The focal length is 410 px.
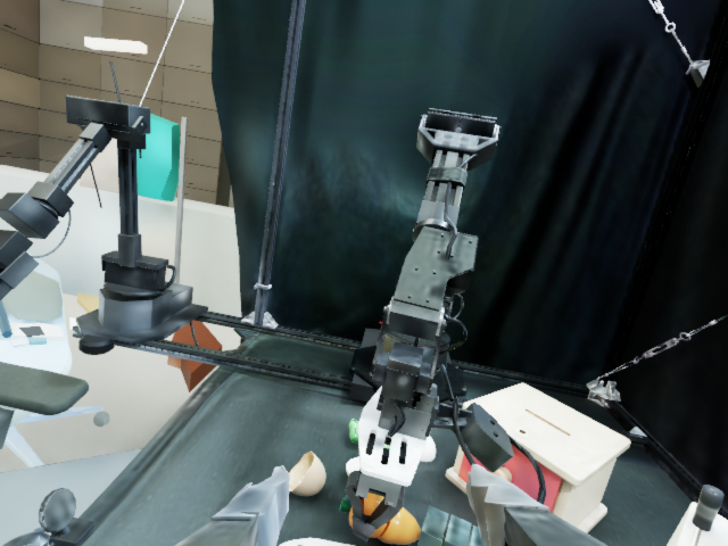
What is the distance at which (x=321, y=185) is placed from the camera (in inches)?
32.15

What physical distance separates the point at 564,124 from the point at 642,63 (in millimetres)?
160

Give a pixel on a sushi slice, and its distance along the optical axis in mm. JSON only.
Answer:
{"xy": [432, 530], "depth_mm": 402}

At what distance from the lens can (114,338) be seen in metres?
0.70

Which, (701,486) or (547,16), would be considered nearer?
(701,486)

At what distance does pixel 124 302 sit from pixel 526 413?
0.66 m

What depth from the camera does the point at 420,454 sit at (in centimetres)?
36.2

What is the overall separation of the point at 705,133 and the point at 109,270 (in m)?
1.09

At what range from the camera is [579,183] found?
0.78 m

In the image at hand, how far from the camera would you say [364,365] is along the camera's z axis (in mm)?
721

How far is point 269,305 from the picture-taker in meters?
0.90

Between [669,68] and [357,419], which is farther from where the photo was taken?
[669,68]

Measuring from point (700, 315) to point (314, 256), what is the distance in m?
0.69

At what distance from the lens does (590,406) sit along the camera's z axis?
2.695 ft

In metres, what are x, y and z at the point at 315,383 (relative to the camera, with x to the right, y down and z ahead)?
(-0.084, 0.194, 0.709)

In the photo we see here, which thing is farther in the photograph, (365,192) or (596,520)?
(365,192)

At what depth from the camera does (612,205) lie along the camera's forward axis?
2.572 feet

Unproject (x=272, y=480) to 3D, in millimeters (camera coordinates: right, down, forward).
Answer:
(-29, 66, 129)
